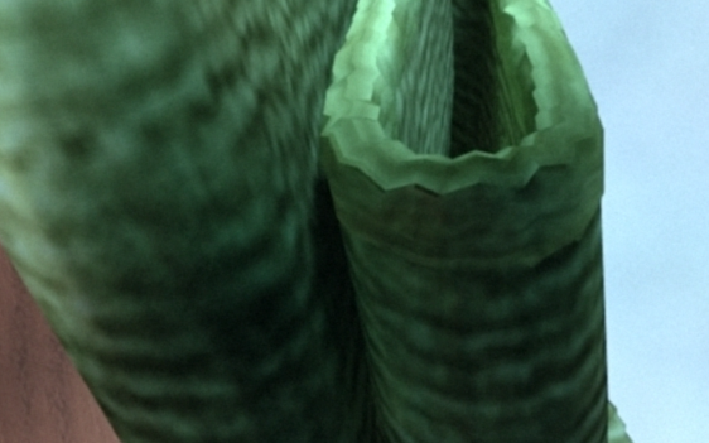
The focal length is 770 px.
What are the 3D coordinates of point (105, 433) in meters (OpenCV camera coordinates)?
(-0.093, 0.079, 0.291)

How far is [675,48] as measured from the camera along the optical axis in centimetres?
27.5

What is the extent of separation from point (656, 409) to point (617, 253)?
0.060 metres

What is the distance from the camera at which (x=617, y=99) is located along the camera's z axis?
0.289 metres

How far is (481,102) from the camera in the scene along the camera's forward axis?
3.33 inches

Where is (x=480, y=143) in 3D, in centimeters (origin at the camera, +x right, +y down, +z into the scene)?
(1.4, -0.9, 8.7)

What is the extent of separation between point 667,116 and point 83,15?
28.0 centimetres

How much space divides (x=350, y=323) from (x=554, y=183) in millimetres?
17

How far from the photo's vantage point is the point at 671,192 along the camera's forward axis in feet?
0.904

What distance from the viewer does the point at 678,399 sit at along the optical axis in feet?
0.898

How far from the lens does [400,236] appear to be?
0.028m

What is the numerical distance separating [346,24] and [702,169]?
0.811ft

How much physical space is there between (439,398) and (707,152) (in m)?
0.265

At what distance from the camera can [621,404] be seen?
28.8 centimetres

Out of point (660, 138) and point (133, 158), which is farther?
point (660, 138)

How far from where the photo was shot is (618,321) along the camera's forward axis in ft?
0.946

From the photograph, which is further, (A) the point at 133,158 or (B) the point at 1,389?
(B) the point at 1,389

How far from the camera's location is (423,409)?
0.114 ft

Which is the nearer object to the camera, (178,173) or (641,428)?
(178,173)

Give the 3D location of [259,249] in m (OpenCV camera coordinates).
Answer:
(-0.004, 0.001, 0.032)
